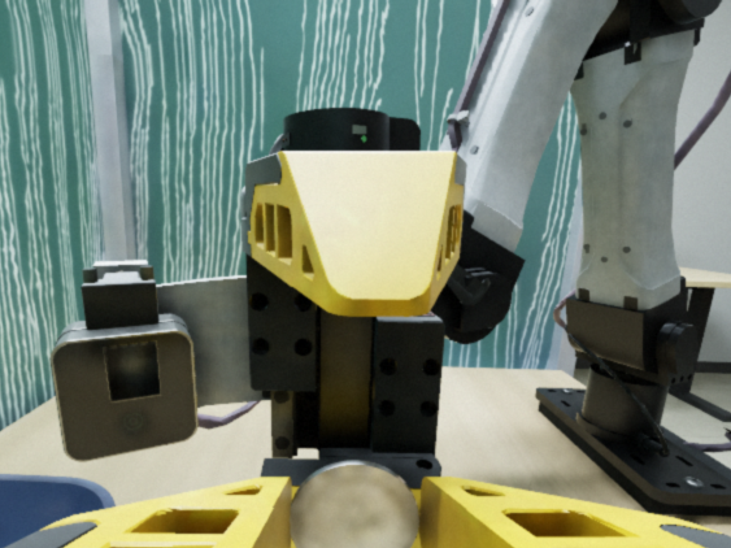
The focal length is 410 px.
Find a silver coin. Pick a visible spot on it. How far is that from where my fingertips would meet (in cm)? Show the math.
Where the fingertips would meet: pixel (353, 503), depth ≈ 7.7 cm
Silver coin: pixel (365, 529), depth ≈ 7.6 cm
Forward = object depth − fingertip depth = 7.6 − 7.7 = -0.1 cm
Right of the fingertips ≈ 0.2 cm
Down from the fingertips ≈ 0.4 cm
Total distance = √(forward² + right² + down²) = √((-0.1)² + 0.2² + 0.4²) = 0.5 cm
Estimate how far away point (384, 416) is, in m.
0.150
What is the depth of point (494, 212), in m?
0.240
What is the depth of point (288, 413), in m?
0.160
